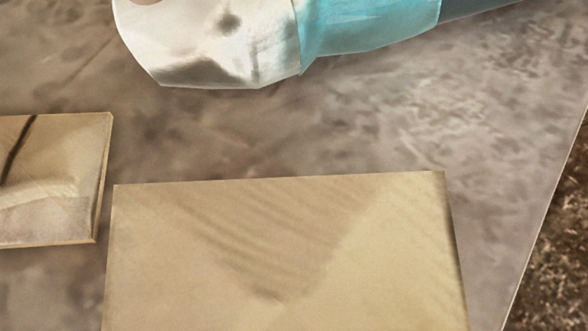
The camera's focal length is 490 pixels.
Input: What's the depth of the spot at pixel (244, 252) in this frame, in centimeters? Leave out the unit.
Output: 10
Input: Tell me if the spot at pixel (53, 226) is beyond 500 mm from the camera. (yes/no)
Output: no
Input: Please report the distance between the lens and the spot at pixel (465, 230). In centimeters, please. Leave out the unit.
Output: 21
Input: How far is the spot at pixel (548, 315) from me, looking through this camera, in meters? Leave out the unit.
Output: 0.92
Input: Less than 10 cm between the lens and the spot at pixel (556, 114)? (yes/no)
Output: no
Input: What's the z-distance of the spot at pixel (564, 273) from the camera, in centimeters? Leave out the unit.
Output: 95
